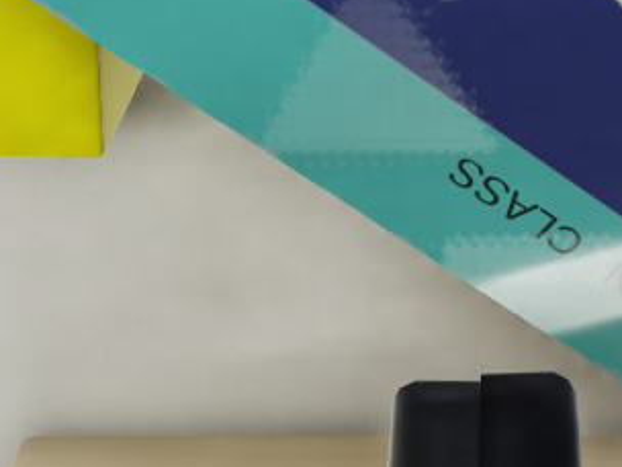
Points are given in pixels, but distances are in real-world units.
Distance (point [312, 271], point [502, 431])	18.0 cm
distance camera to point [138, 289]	29.1 cm
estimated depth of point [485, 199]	22.5 cm
